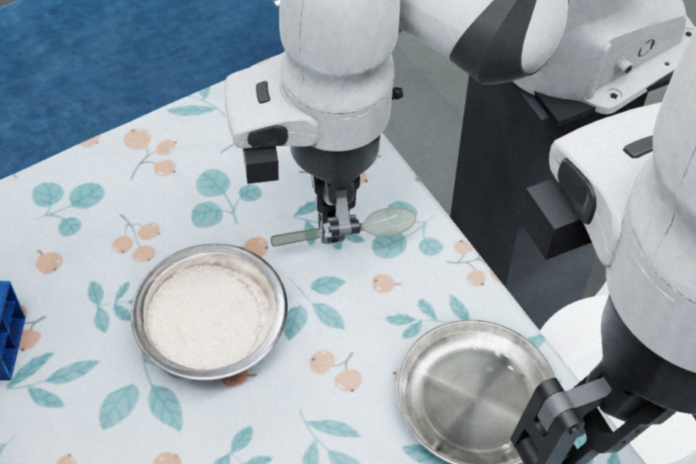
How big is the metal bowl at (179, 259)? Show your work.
Real span ≈ 13.6 cm
Opposite edges: (130, 311), (287, 311)
Span in pixels = 287 - 130 = 157 px
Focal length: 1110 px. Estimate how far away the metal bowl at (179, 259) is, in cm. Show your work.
Distance = focal length · real span / span in pixels = 1110 · 13.6 / 157 = 96.2 cm
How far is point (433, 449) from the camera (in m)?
0.91
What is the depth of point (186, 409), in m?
0.95
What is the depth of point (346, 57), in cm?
78.4
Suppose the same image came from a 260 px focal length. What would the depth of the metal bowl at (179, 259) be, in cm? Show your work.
Distance = focal length · real span / span in pixels = 260 · 13.6 / 157 = 22.5 cm
